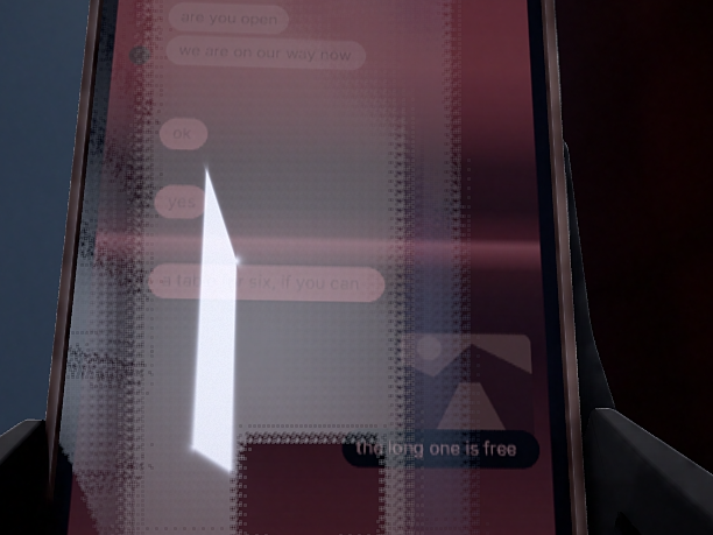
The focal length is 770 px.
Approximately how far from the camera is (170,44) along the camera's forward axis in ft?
0.41

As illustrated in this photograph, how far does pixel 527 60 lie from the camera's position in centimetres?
12.6

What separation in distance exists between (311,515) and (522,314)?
0.138ft

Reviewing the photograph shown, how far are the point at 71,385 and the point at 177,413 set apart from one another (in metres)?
0.02

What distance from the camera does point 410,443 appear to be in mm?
110

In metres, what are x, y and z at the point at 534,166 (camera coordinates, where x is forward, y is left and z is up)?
(0.122, -0.028, 0.016)

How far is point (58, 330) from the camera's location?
11.1 cm

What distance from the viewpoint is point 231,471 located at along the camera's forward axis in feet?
0.35

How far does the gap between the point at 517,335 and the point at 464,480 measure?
23 millimetres

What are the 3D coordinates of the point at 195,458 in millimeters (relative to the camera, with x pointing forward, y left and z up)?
(108, 22, -27)

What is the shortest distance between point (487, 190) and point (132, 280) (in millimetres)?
55

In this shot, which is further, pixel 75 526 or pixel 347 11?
pixel 347 11

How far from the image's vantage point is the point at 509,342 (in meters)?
0.11

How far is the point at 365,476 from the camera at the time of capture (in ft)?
0.36

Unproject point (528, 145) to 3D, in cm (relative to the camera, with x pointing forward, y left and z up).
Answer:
(12.2, -2.7, 1.9)

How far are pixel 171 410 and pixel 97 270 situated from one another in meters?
0.02

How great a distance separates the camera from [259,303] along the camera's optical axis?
0.373 feet

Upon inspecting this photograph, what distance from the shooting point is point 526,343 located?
0.11 metres

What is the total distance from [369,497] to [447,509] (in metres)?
0.01
